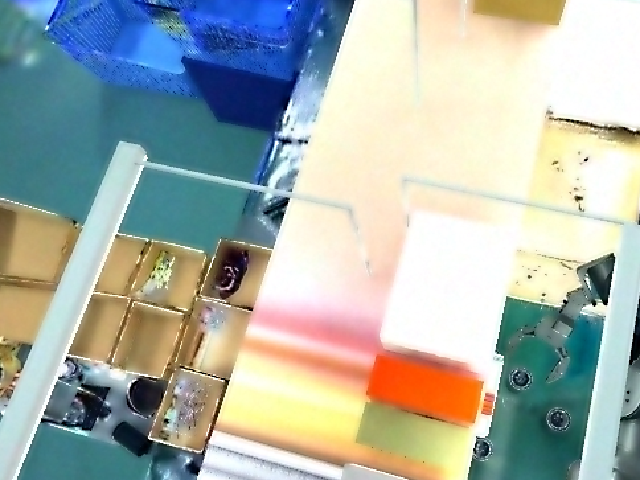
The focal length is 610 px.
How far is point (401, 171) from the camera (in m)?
1.399
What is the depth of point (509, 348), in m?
1.628
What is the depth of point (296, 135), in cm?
205.9
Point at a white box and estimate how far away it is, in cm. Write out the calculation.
Position in the image: (431, 310)
Endpoints: (431, 360), (463, 219)
Size in pixels = √((463 − 431)² + (360 − 219)²) = 145 px
Real size ≈ 28.7 cm
Distance = focal length × real size ÷ size in pixels = 610 × 28.7 ÷ 145 = 120.7 cm
